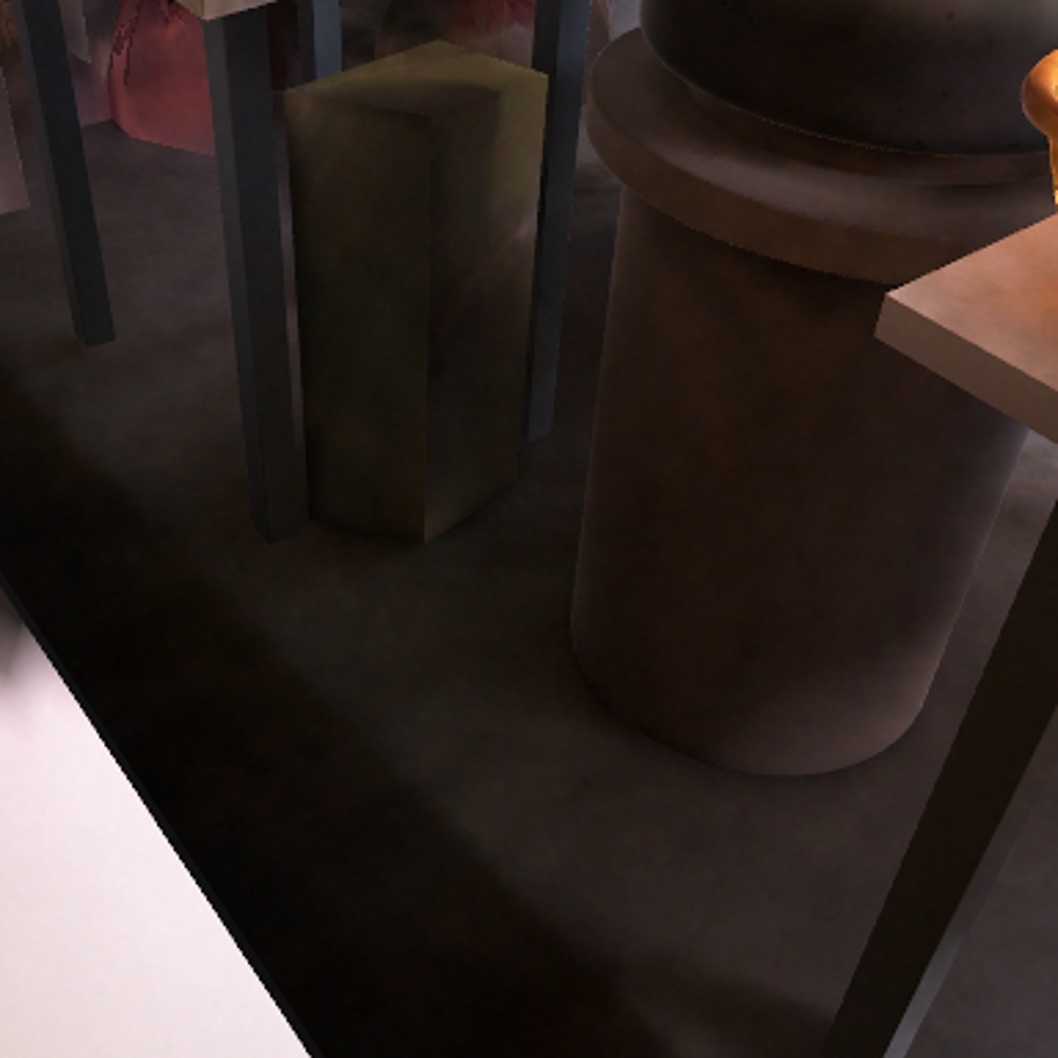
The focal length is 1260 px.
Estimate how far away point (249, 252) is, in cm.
91.7
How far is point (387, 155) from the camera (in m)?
0.89
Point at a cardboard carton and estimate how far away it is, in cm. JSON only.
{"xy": [387, 381], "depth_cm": 101.2}
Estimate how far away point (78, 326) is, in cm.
130.3
